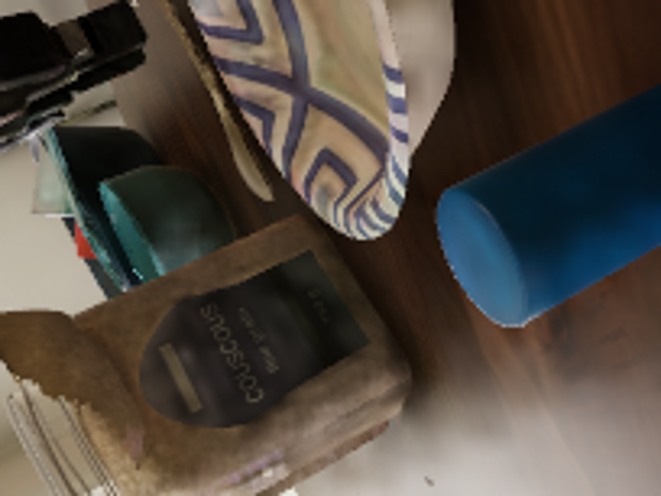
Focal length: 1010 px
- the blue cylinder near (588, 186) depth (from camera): 7.1 inches
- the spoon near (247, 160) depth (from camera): 20.5 inches
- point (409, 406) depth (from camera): 18.6 inches
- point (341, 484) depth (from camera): 27.2 inches
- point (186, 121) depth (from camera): 23.9 inches
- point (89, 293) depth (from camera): 86.6 inches
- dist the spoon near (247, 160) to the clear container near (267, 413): 6.0 inches
